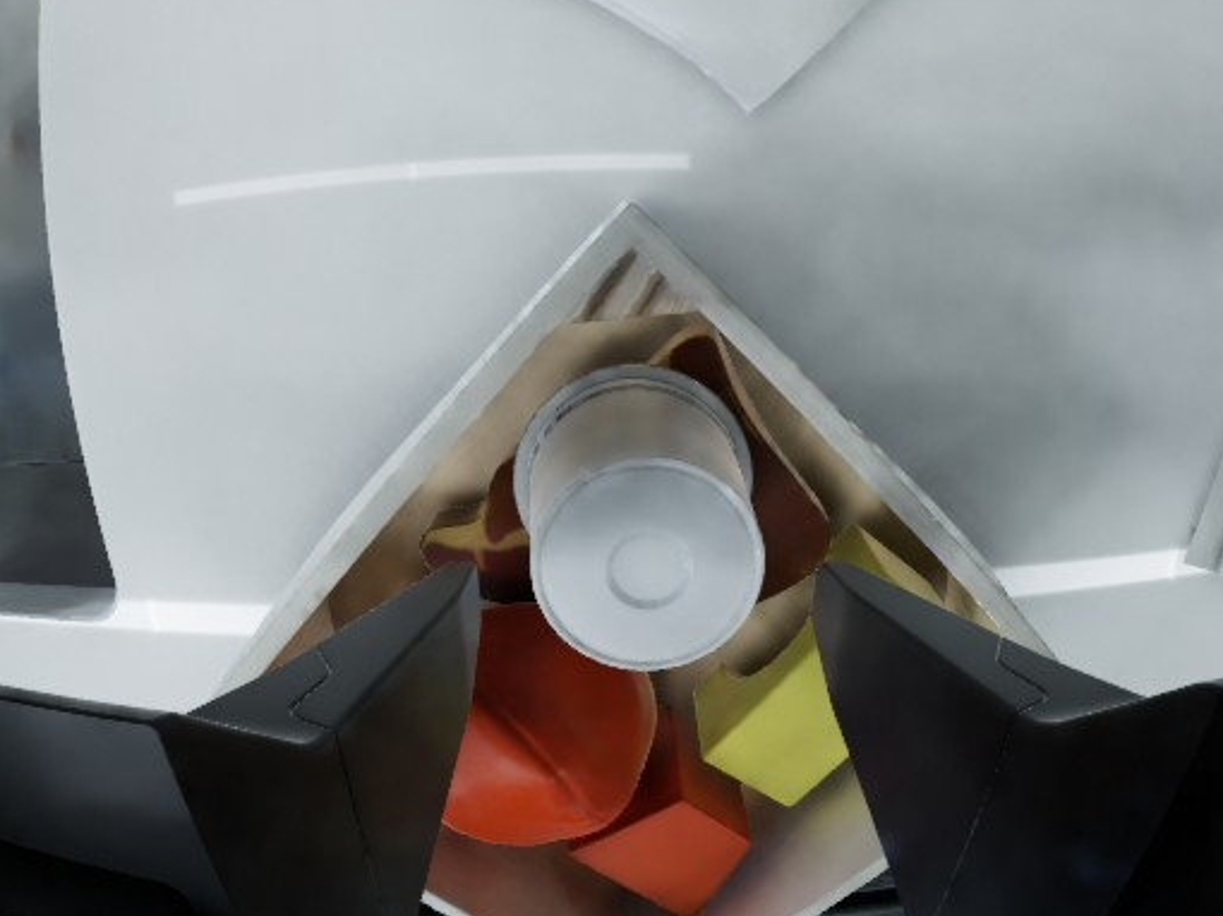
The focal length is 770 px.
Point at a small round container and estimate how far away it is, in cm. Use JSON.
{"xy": [655, 504], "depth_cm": 11.7}
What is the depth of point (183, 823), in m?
0.04
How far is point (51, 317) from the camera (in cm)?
32.3
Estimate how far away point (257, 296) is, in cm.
16.3
